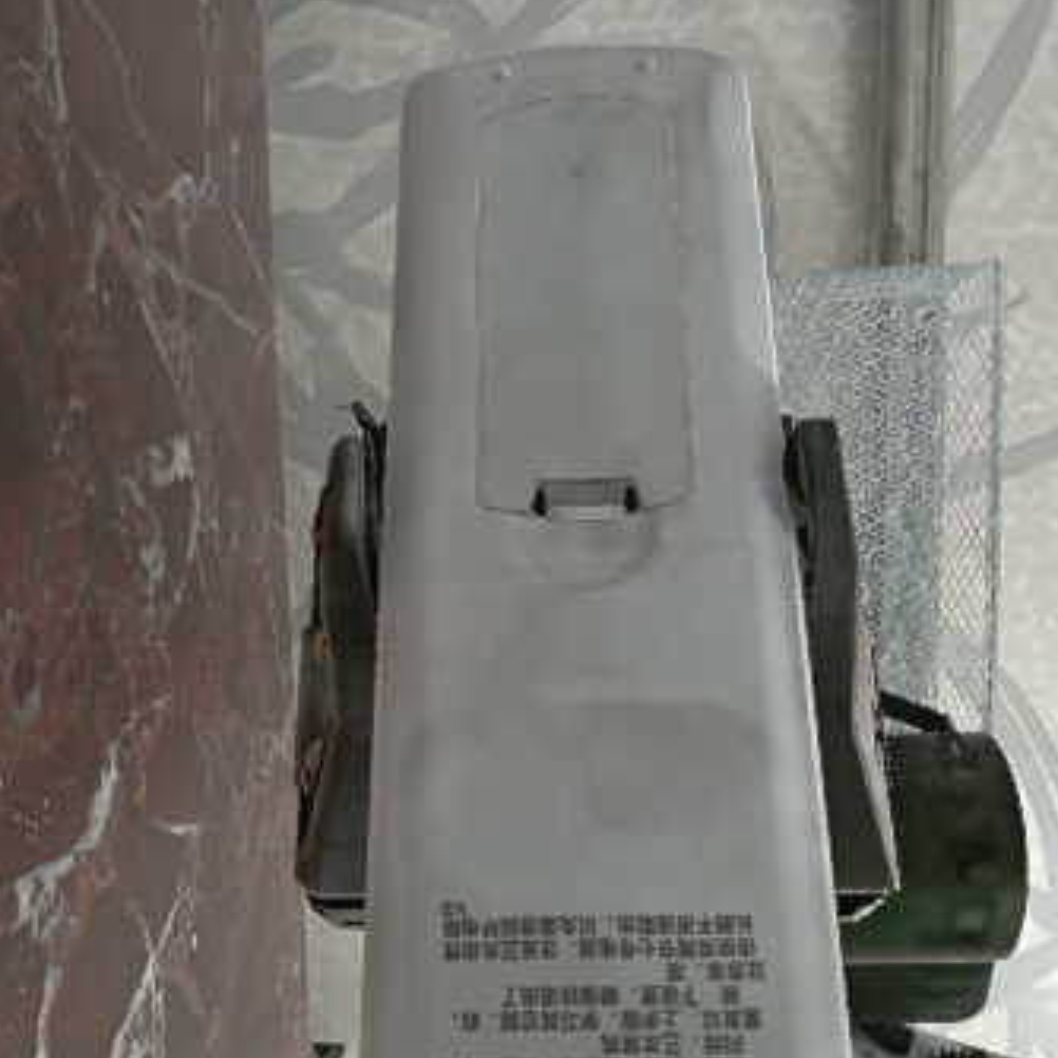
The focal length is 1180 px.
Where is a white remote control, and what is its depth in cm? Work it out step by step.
Pixel: (536, 799)
Endpoints: (367, 842), (829, 855)
Span in pixels = sqrt((829 - 367)^2 + (855 - 842)^2) = 462 px
True span ≈ 4.7 cm
Distance = focal length * true span / span in pixels = 1180 * 4.7 / 462 = 12.0 cm
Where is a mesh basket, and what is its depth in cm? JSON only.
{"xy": [999, 413], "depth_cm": 57.6}
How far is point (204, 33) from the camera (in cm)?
51.8
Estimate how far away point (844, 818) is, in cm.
16.8
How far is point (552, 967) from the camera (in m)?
0.114
